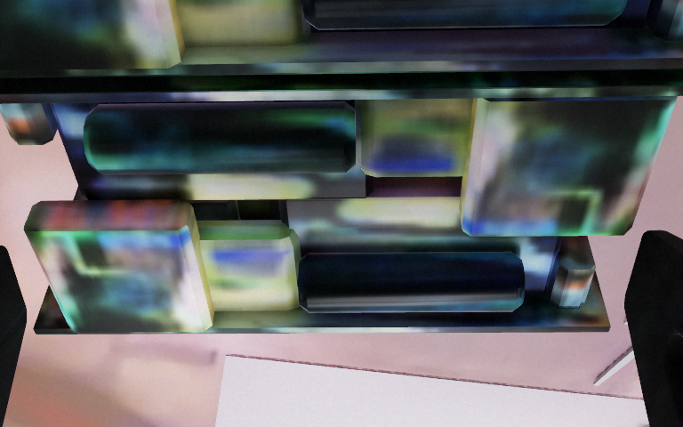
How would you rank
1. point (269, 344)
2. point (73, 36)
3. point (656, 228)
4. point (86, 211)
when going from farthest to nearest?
point (269, 344), point (656, 228), point (86, 211), point (73, 36)

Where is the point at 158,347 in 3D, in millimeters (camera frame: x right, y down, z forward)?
(-70, 51, 301)

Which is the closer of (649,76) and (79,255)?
(649,76)

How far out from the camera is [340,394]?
32.3 cm

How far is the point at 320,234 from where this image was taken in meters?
0.115

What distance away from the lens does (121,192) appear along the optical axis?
0.109 metres

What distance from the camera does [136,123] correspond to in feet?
0.307

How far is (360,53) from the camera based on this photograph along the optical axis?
87 millimetres

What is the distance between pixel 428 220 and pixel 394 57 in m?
0.032

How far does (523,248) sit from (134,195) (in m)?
0.057

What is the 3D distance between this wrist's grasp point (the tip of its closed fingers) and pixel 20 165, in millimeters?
154

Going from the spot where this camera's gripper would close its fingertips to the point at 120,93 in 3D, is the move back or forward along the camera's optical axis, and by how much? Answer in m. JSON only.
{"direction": "back", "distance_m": 0.024}

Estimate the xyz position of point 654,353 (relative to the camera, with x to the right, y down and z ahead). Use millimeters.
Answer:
(42, 19, 104)

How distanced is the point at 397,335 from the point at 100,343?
0.113m

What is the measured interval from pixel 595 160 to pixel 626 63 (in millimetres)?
14

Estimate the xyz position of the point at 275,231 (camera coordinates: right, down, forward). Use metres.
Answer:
(-0.010, 0.003, 0.113)

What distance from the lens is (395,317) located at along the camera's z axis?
122 millimetres

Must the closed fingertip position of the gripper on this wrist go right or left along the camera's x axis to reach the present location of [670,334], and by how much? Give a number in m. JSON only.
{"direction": "right", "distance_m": 0.045}

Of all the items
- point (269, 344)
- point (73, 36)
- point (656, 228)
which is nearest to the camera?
point (73, 36)

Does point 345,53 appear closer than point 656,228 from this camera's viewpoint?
Yes

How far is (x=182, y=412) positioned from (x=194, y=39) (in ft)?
0.898

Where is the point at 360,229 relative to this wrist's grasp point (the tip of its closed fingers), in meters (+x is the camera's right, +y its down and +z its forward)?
(0.006, -0.006, 0.000)

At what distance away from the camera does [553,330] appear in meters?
0.121

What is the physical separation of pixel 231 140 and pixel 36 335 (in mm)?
234

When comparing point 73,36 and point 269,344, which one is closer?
point 73,36

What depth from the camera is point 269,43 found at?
88 mm

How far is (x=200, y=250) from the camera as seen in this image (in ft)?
0.373
